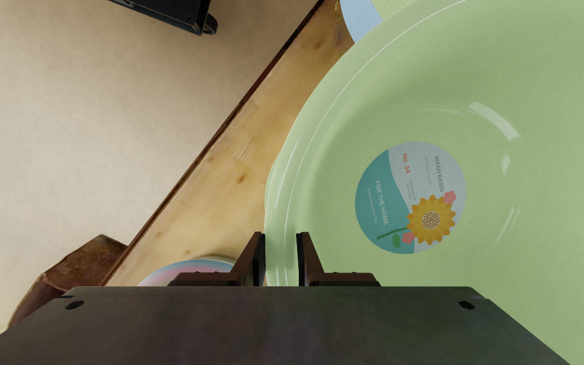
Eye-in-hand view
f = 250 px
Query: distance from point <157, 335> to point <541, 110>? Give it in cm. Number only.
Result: 34.3
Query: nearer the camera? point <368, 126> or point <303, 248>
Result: point <303, 248>
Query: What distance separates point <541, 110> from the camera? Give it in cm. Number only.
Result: 23.6
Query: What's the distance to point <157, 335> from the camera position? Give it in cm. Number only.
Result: 6.5
